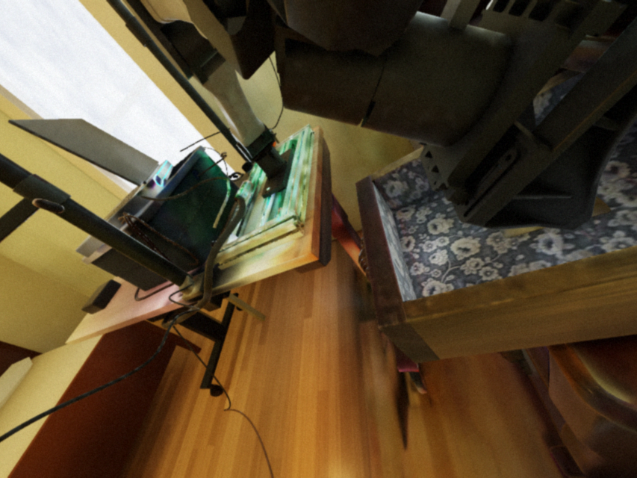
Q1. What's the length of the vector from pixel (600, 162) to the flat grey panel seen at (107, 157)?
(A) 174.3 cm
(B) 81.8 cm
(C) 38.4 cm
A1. (B)

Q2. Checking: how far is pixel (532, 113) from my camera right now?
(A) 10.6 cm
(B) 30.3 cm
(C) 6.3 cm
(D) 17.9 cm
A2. (D)

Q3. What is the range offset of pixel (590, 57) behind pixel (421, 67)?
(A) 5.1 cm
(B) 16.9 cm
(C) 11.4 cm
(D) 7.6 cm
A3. (A)

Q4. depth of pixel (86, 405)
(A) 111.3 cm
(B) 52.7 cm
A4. (A)

